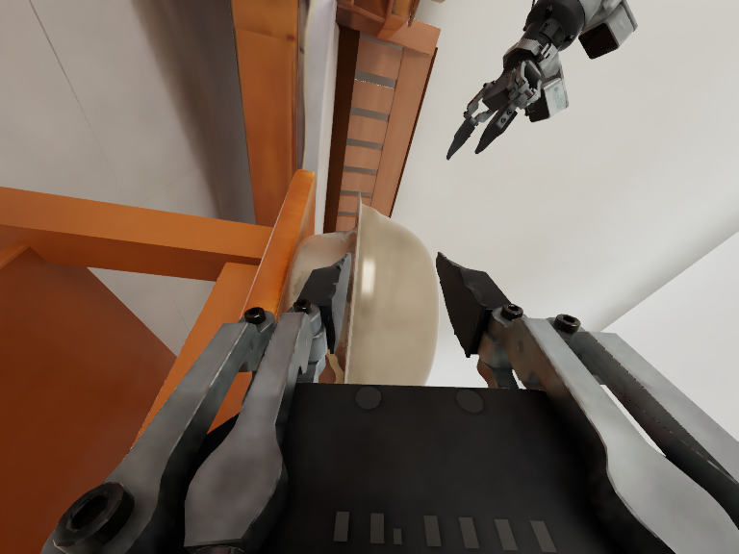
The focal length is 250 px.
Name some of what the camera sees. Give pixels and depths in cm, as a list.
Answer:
- large beige mixing bowl [392, 356]: 17.8 cm

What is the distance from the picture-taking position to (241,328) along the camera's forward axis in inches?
2.22

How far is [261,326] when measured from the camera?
0.068m

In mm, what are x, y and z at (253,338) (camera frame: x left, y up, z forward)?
(29, -15, 61)

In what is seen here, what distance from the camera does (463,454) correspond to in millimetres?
39

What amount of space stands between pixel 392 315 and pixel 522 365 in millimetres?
121

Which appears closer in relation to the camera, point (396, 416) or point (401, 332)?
point (396, 416)

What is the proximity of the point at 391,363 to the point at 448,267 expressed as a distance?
99 millimetres

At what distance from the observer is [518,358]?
0.060 metres

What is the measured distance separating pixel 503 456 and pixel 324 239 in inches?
8.32

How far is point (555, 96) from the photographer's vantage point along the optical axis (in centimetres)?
33.4

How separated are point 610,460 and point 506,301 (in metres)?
0.052

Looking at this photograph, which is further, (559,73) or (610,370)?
(559,73)

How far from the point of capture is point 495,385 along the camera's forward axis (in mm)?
72

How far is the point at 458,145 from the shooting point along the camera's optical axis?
1.340ft

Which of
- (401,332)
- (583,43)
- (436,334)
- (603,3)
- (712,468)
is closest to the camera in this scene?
(712,468)

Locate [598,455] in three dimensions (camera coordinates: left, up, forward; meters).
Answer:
(-0.032, -0.025, 0.035)

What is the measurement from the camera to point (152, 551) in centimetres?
2.8
